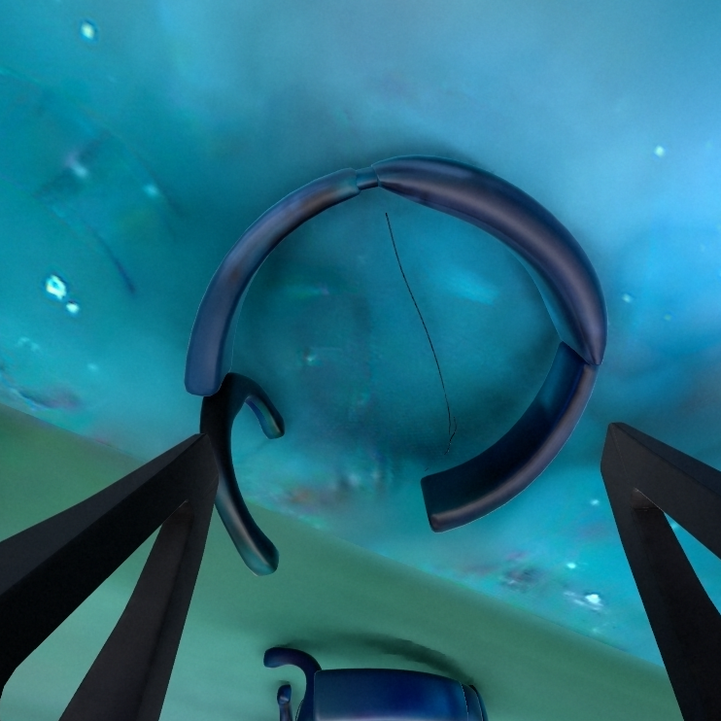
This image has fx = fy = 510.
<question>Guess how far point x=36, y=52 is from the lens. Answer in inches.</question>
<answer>~7.0 in.</answer>
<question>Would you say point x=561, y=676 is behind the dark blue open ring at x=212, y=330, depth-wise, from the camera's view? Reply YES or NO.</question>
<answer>YES.</answer>
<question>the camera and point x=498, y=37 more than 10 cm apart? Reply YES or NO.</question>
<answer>YES.</answer>
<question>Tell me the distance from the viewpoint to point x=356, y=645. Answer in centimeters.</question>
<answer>~36.5 cm.</answer>
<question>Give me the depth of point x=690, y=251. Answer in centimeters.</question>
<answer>~20.4 cm.</answer>
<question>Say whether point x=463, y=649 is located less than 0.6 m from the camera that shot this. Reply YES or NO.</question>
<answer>YES.</answer>
